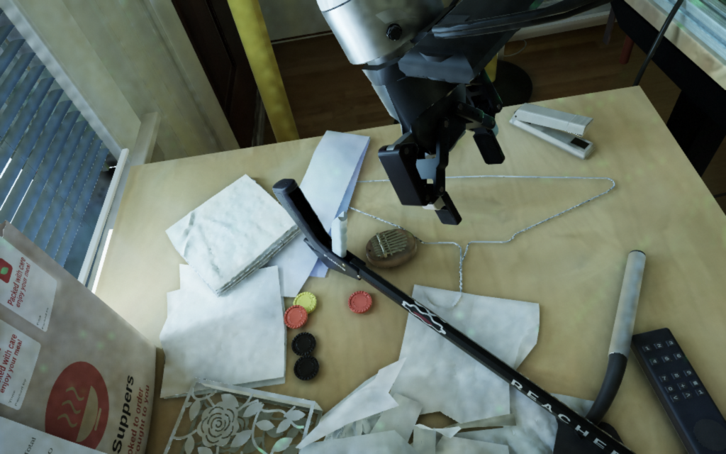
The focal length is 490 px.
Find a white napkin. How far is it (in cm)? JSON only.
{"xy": [211, 341], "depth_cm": 64.2}
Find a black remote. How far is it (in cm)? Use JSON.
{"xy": [666, 381], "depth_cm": 53.2}
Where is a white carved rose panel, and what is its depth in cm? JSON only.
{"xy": [311, 406], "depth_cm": 55.3}
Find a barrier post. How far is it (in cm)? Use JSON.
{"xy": [244, 15], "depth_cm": 105.1}
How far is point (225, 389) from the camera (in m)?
0.60
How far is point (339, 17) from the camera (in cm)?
37.1
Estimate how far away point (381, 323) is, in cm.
64.3
